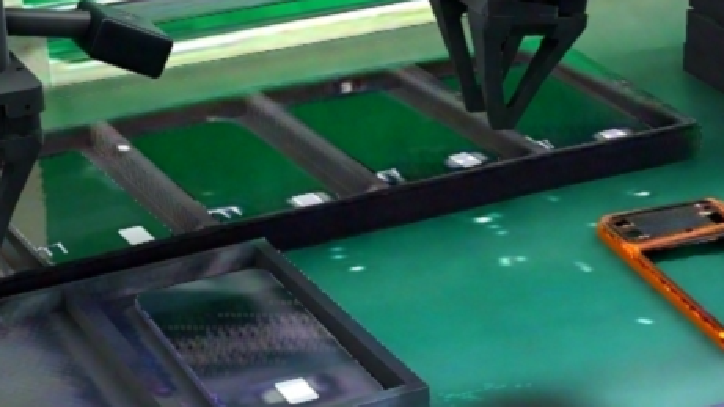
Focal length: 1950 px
Question: Which has more distance from the camera: the surface at <668, 38> or the surface at <718, 264>?
[a] the surface at <668, 38> [b] the surface at <718, 264>
Answer: [a]

Question: Which has more distance from the camera: the surface at <390, 7> or the surface at <581, 201>?
[a] the surface at <581, 201> [b] the surface at <390, 7>
Answer: [b]

Question: Quick sanity check: the surface at <429, 349> more than 500 mm out from the camera?
[a] No [b] Yes
Answer: [b]

Question: Could you estimate how far the surface at <288, 376> is from the camera?
[a] 923 mm [b] 258 mm [c] 488 mm
Answer: [a]

